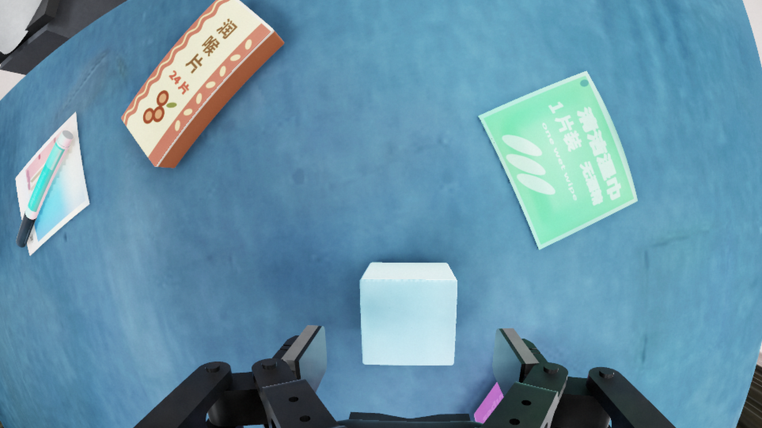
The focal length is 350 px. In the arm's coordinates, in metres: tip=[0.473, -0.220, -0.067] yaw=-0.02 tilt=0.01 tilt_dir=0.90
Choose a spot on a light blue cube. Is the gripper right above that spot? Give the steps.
Light blue cube: at (400, 330)
Spot straight below the gripper: (410, 323)
Gap right in the picture ≈ -0.005 m
Gap up in the picture ≈ -0.004 m
Picture right, in the arm's axes = (cos(yaw), sin(yaw)) = (cos(-0.02), sin(-0.02)) = (1.000, -0.020)
Picture up, in the arm's axes = (-sin(yaw), cos(yaw)) = (0.020, 1.000)
Move = gap right × picture right + gap up × picture up = -0.005 × (1.000, -0.020) + (-0.004) × (0.020, 1.000) = (-0.005, -0.004) m
Target = tip + move = (0.473, -0.220) + (-0.005, -0.004) = (0.468, -0.224) m
Length of the move = √((-0.005)² + (-0.004)²) = 0.006 m
Lined up (within 0.02 m)? 0.006 < 0.02, so yes
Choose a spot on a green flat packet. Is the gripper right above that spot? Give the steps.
Green flat packet: at (544, 142)
Spot straight below the gripper: (410, 323)
Gap right in the picture ≈ 0.085 m
Gap up in the picture ≈ 0.104 m
Picture right, in the arm's axes = (cos(yaw), sin(yaw)) = (cos(-0.02), sin(-0.02)) = (1.000, -0.020)
Picture up, in the arm's axes = (-sin(yaw), cos(yaw)) = (0.020, 1.000)
Move = gap right × picture right + gap up × picture up = 0.085 × (1.000, -0.020) + 0.104 × (0.020, 1.000) = (0.087, 0.102) m
Target = tip + move = (0.473, -0.220) + (0.087, 0.102) = (0.560, -0.118) m
Length of the move = √(0.087² + 0.102²) = 0.134 m
Lined up (within 0.02 m)? 0.134 ≥ 0.02, so no
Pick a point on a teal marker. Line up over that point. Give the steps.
Teal marker: at (40, 194)
Spot straight below the gripper: (410, 323)
Gap right in the picture ≈ -0.353 m
Gap up in the picture ≈ 0.089 m
Picture right, in the arm's axes = (cos(yaw), sin(yaw)) = (cos(-0.02), sin(-0.02)) = (1.000, -0.020)
Picture up, in the arm's axes = (-sin(yaw), cos(yaw)) = (0.020, 1.000)
Move = gap right × picture right + gap up × picture up = -0.353 × (1.000, -0.020) + 0.089 × (0.020, 1.000) = (-0.351, 0.096) m
Target = tip + move = (0.473, -0.220) + (-0.351, 0.096) = (0.122, -0.124) m
Length of the move = √((-0.351)² + 0.096²) = 0.364 m
Lined up to begin with (within 0.02 m)? 0.364 ≥ 0.02, so no
